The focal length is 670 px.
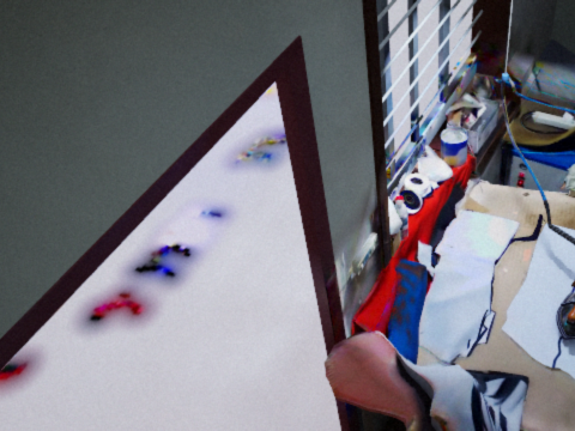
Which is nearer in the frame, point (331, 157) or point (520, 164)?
point (331, 157)

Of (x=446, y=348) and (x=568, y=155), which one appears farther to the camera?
(x=568, y=155)

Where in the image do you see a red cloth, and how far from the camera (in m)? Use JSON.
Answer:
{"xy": [381, 297], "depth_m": 2.577}

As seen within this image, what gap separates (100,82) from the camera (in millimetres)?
1103

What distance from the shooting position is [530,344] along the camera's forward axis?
8.047ft

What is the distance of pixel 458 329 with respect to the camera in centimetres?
252.0

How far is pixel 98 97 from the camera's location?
1.11 m

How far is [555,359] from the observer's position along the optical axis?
7.828 feet

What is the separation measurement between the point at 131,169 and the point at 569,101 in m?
2.81

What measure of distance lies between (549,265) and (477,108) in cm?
80.5

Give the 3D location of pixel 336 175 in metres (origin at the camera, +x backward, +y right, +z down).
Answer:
(-2.011, 0.145, -0.120)

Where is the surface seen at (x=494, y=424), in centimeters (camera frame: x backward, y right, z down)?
(-213.1, 65.3, 66.1)

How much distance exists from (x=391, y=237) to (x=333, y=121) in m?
0.84

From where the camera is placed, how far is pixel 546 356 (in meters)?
2.40

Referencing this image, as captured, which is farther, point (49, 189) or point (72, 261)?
point (72, 261)

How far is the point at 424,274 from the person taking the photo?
2.69 metres

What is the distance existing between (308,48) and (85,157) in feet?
2.42

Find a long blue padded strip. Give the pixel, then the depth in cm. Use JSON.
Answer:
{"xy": [410, 322], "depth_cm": 252.8}

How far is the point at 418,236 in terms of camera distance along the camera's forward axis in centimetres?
279.8
